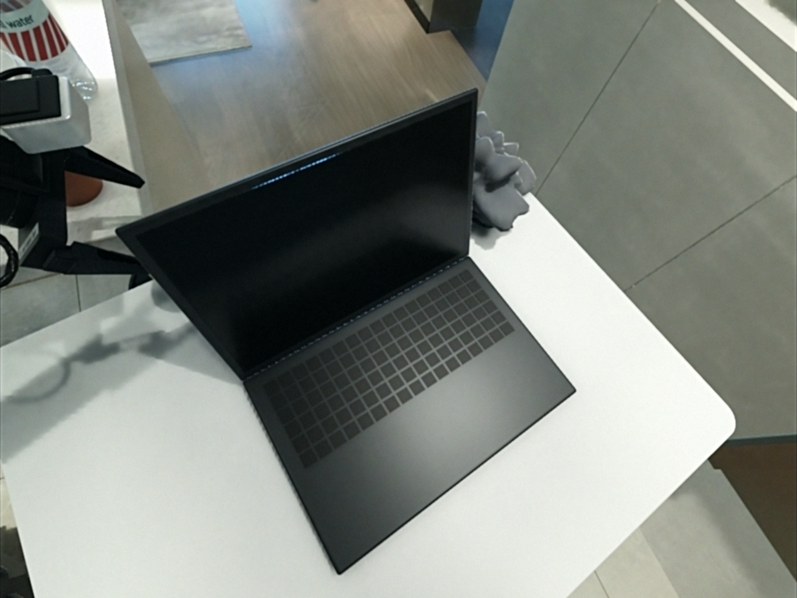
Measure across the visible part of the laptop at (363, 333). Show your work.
Real span ≈ 39.3 cm
Opposite edges: (295, 158), (431, 504)
Span in the image = sqrt((431 - 295)^2 + (504 - 158)^2) = 372 px
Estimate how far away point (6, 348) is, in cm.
47.2
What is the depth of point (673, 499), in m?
1.178
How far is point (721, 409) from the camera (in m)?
0.524
